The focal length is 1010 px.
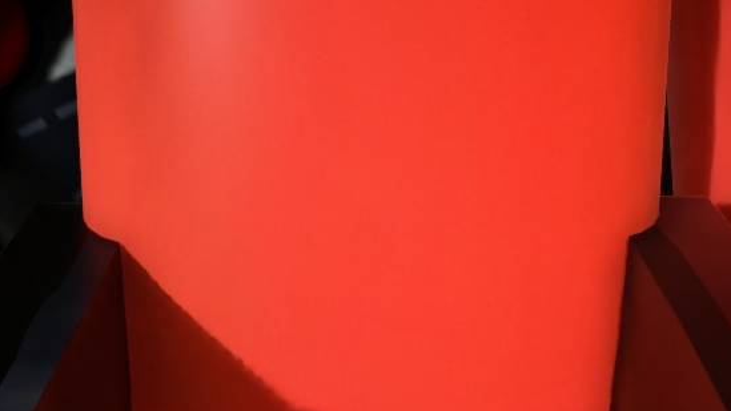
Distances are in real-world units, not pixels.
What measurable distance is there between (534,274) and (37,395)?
30mm

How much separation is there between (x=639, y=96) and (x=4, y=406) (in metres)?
0.040

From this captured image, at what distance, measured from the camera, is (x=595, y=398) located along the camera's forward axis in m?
0.064

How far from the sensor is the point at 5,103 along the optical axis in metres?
0.084

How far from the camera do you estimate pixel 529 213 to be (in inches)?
2.40

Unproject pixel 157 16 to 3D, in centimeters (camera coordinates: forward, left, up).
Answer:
(6.0, 1.2, 1.1)

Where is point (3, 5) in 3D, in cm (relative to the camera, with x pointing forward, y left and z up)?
(8.0, 2.9, 1.6)

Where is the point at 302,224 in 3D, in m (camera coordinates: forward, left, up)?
(0.061, 0.004, -0.001)

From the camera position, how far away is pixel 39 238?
0.208ft

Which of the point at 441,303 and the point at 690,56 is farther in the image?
the point at 690,56

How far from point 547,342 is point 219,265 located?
0.021 meters

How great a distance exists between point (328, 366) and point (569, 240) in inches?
0.66

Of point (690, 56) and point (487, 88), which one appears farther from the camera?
point (690, 56)

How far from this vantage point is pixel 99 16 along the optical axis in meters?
0.061

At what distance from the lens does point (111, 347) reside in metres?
0.060

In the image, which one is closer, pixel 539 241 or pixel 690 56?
pixel 539 241

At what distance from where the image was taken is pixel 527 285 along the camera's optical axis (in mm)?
62

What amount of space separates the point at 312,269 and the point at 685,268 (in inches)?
0.87

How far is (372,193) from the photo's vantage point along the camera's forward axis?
60 mm

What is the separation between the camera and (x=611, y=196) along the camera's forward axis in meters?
0.062
